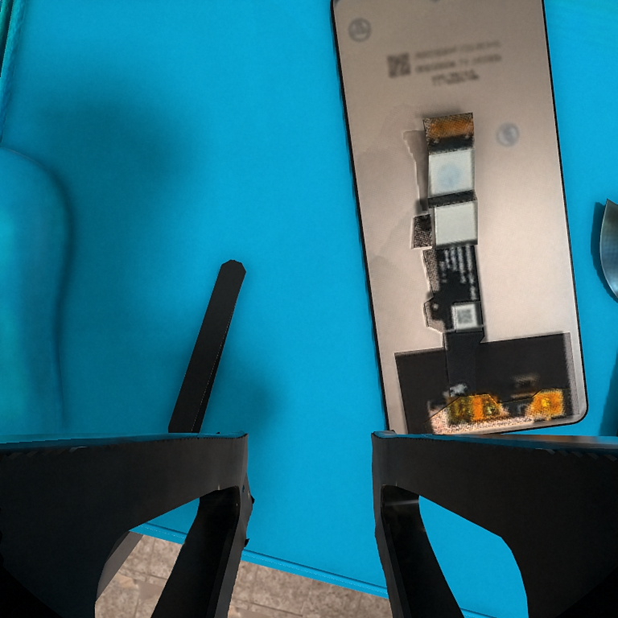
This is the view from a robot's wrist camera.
In three-dimensional space, how far apart are point x=361, y=473 and the black tweezers seen at x=206, y=368 (mm)? Tell me briefly. Close to 70 millimetres.
Farther one, point x=431, y=596 or the black tweezers seen at x=206, y=368? Tell me briefly. The black tweezers seen at x=206, y=368 is deeper.
Estimate how far from the lens point x=268, y=185 is. Report lengths in mm. Tell me briefly. 149 millimetres from the camera.
i need the depth for point x=369, y=342
Report lengths in mm. Tell me briefly. 150 millimetres, roughly.
